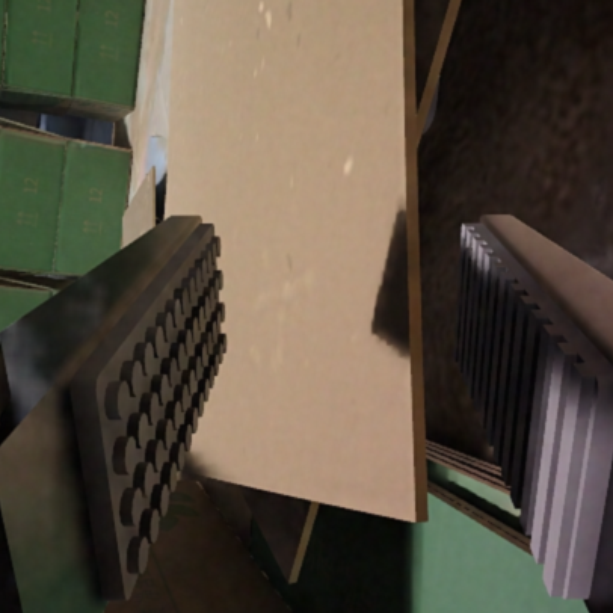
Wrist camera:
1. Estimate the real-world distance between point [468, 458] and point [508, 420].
15.2 centimeters.
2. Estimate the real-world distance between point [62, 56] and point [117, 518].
103.3 centimeters.
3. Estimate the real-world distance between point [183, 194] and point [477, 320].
18.6 centimeters.
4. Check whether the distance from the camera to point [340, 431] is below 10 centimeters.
No.
